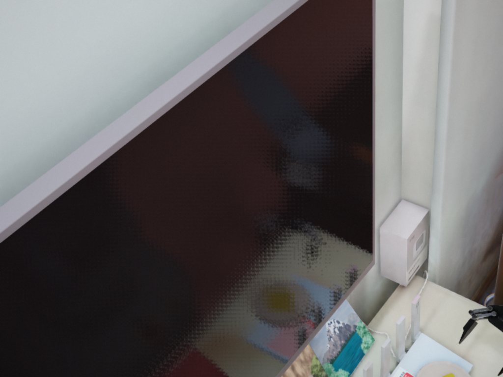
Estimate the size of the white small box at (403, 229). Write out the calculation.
Real span ≈ 21.1 cm
Opposite edges: (401, 284), (405, 200)
Span in the image = √((405 - 401)² + (284 - 200)²) = 84 px
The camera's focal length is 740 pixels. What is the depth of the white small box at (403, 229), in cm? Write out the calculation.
Distance from the camera = focal length × real span / span in the image = 740 × 21.1 / 84 = 185.9 cm
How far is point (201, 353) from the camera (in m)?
1.078
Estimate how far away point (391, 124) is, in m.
1.594
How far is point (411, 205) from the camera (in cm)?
177.6
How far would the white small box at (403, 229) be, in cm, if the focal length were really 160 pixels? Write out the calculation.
Distance from the camera = focal length × real span / span in the image = 160 × 21.1 / 84 = 40.2 cm
